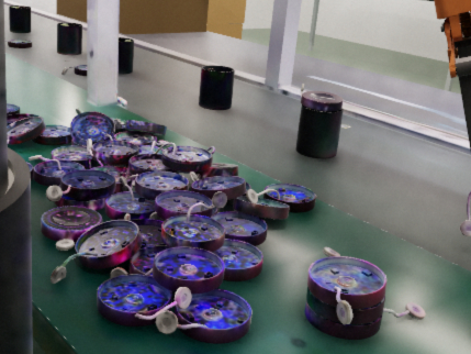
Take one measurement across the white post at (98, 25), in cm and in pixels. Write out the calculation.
Actual size ≈ 5.4 cm
Opposite edges: (86, 25), (118, 26)
Size in pixels = √((118 - 86)² + (26 - 25)²) = 32 px
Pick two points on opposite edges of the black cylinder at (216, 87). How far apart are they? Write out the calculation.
Actual size ≈ 6.0 cm
Opposite edges: (199, 86), (232, 89)
Size in pixels = √((232 - 199)² + (89 - 86)²) = 33 px
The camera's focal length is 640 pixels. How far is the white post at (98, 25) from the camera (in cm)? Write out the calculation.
Depth = focal length × actual size / size in pixels = 640 × 5.4 / 32 = 108.0 cm
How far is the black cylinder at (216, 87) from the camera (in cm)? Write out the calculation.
Depth = focal length × actual size / size in pixels = 640 × 6.0 / 33 = 116.4 cm
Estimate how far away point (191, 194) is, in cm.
69.9
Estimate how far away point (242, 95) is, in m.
1.310
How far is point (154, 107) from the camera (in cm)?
117.0
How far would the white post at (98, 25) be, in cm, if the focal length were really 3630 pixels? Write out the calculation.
Depth = focal length × actual size / size in pixels = 3630 × 5.4 / 32 = 612.6 cm
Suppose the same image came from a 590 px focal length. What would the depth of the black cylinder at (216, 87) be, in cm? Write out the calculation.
Depth = focal length × actual size / size in pixels = 590 × 6.0 / 33 = 107.3 cm
